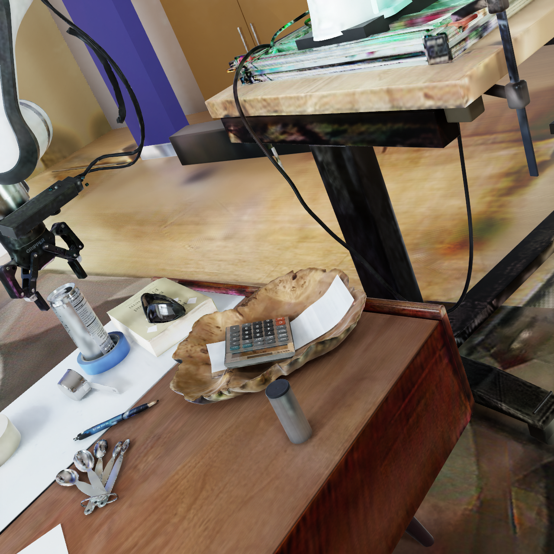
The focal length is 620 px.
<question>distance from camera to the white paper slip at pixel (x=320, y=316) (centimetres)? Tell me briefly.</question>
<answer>Looks like 94.5 cm.</answer>
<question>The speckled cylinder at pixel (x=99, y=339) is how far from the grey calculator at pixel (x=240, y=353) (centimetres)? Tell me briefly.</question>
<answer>Roughly 33.9 cm in a straight line.</answer>
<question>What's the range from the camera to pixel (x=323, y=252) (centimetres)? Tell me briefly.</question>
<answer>Estimated at 209.0 cm.</answer>
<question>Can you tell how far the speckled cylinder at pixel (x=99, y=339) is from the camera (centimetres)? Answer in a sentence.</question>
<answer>Its depth is about 110.1 cm.</answer>
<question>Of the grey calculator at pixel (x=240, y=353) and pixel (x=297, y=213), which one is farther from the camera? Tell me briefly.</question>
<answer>Pixel (x=297, y=213), by depth.</answer>
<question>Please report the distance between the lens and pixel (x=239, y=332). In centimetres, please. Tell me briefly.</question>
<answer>95.3 cm, roughly.</answer>
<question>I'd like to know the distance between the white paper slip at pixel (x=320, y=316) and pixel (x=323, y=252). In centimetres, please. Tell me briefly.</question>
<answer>Straight line: 115.7 cm.</answer>
